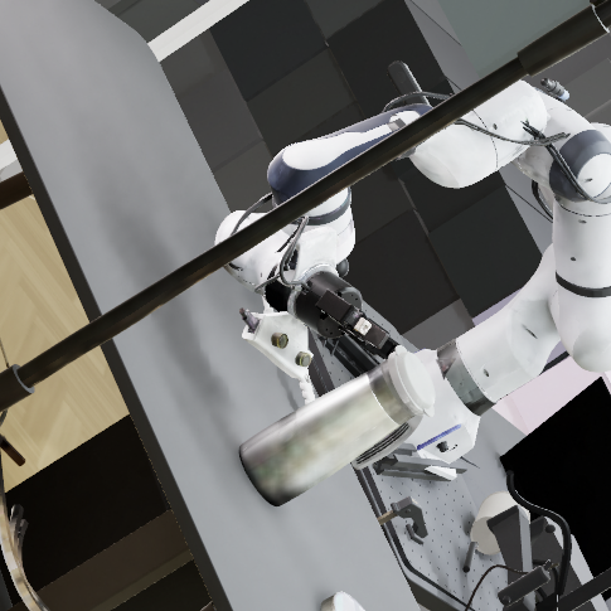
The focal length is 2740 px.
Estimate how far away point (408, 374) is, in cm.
337.2
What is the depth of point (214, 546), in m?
3.183
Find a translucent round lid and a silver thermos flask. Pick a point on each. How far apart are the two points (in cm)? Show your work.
Translucent round lid: pixel (406, 377), depth ~ 337.0 cm
Silver thermos flask: pixel (304, 442), depth ~ 340.5 cm
Difference in the image plane ~ 14.9 cm
Depth difference = 340.5 - 337.0 = 3.5 cm
Straight-line distance = sqrt(difference in the image plane**2 + depth difference**2) = sqrt(14.9**2 + 3.5**2) = 15.3 cm
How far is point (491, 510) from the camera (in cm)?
422.6
